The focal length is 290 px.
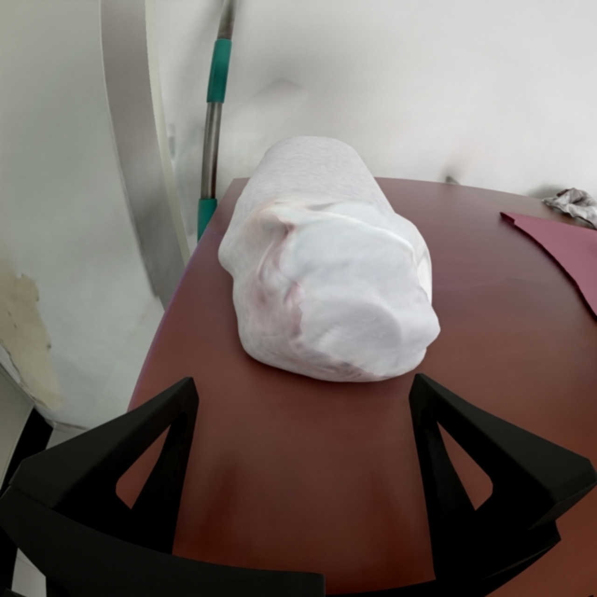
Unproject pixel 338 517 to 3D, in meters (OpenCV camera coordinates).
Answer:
(0.018, 0.098, 0.107)

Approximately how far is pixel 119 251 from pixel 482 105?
26.88 inches

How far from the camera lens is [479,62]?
1.111 feet

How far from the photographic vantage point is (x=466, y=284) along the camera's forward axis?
23.7cm

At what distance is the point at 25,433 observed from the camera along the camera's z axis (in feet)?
2.224

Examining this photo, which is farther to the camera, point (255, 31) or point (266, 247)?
point (255, 31)

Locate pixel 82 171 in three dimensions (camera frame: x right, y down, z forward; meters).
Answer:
(-0.296, -0.174, 0.302)

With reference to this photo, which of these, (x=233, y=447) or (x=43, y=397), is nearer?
(x=233, y=447)

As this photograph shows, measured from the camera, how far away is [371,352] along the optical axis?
0.403ft

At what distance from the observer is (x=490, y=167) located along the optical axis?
0.474 m

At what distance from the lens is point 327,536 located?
0.327 ft

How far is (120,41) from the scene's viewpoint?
0.752 feet

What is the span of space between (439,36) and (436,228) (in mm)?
370

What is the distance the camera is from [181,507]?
0.107 m

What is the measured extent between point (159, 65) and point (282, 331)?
1.692ft

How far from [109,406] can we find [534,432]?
936 millimetres

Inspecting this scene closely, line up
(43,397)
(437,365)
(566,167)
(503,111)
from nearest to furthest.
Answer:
1. (437,365)
2. (503,111)
3. (566,167)
4. (43,397)
